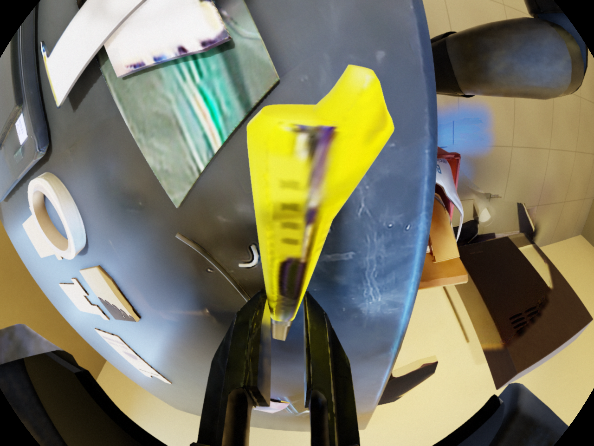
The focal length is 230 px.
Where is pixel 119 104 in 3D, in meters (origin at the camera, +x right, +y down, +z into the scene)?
(-0.111, -0.074, 0.104)

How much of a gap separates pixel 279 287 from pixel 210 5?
0.13 m

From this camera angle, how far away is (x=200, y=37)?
3.14 inches

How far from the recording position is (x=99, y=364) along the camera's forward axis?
768 millimetres

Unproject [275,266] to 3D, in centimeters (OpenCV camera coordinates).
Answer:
(-0.7, 1.4, 7.3)

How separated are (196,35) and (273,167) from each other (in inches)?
3.71

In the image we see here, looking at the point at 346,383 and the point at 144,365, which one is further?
the point at 144,365

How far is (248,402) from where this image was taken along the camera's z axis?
0.06 m

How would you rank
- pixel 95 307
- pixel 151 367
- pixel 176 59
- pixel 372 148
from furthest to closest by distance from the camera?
pixel 151 367
pixel 95 307
pixel 176 59
pixel 372 148

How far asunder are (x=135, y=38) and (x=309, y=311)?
0.17 m

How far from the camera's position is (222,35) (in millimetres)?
79

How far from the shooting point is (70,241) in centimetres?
15.4

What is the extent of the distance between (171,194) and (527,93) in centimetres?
34.7

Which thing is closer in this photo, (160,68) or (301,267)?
(301,267)

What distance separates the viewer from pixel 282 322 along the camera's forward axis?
121mm

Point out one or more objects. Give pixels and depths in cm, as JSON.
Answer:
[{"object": "yellow utility knife", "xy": [290, 179], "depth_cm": 4.9}, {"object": "cream masking tape roll", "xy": [61, 194], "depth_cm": 13.7}, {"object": "rectangular block", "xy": [94, 279], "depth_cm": 20.3}, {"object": "white strip", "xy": [105, 39], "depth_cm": 7.1}]

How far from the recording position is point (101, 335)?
0.31 metres

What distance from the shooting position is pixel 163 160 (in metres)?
0.12
